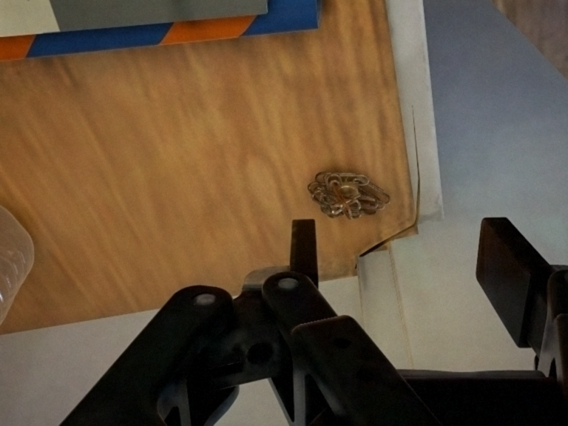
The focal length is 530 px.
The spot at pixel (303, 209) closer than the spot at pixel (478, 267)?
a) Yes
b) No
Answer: b
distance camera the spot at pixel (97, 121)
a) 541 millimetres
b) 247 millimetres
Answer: b
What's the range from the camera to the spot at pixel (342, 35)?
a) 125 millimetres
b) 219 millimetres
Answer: b
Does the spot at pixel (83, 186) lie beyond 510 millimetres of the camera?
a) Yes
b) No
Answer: b
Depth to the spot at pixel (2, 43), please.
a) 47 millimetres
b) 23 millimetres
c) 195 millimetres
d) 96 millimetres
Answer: c
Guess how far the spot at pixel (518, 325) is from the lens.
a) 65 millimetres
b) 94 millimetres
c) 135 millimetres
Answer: c
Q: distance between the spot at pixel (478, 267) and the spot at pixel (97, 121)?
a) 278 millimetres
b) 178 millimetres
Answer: b
